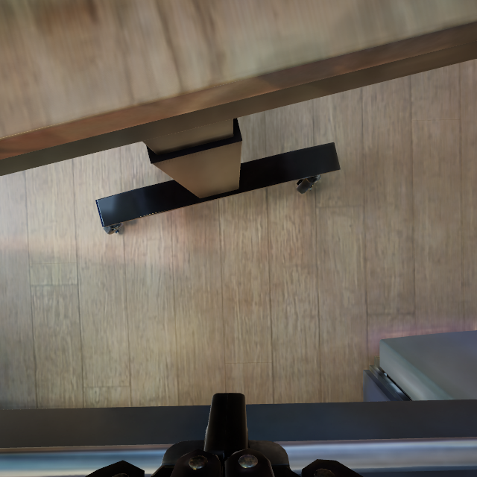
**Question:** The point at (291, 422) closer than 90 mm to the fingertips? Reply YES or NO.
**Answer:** NO

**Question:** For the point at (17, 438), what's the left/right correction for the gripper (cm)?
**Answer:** 15.7 cm left

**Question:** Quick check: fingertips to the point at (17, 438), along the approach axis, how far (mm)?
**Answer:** ~119 mm

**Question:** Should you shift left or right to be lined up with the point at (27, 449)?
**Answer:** left

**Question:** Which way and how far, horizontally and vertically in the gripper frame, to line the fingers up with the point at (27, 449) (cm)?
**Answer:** 10.7 cm left; 4.4 cm down

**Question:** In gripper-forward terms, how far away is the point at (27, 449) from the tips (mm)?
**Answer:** ~50 mm

